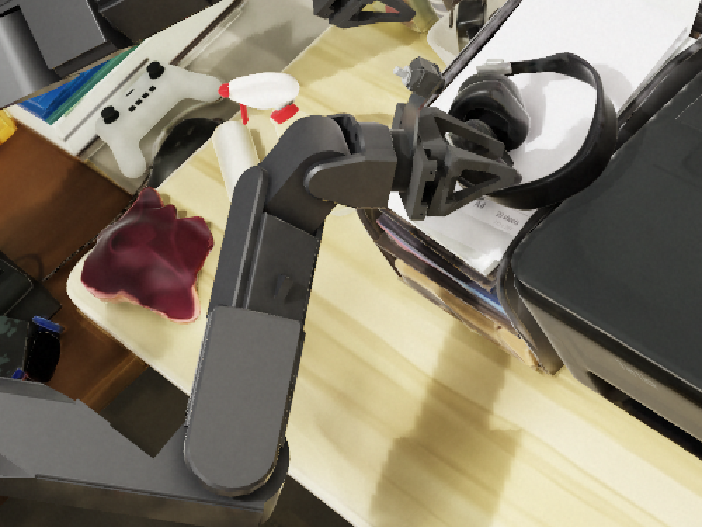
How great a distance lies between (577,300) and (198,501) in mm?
408

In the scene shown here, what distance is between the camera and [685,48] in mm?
2649

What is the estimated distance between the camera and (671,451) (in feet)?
8.36

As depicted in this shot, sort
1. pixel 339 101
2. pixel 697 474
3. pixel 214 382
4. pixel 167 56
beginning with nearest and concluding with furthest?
pixel 214 382 → pixel 697 474 → pixel 339 101 → pixel 167 56

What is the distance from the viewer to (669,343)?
241.7cm

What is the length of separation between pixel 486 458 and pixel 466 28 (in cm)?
49.6

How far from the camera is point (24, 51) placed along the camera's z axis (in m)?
2.89

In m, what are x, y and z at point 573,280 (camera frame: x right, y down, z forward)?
(0.204, 0.015, 2.525)

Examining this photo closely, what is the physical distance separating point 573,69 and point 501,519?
0.43 meters

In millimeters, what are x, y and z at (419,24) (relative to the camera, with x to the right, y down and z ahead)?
(77, -270, 3127)

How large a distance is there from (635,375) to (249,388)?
35.5cm

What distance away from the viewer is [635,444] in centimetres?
257.6

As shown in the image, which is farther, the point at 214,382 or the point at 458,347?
the point at 458,347

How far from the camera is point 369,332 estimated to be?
2.85 metres

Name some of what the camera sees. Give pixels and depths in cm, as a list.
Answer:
- white game controller (120, 121): 327.5 cm
- black headphones (490, 107): 263.6 cm

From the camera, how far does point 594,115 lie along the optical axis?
2.57 m

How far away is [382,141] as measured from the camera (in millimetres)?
2468

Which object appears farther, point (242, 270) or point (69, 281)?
point (69, 281)
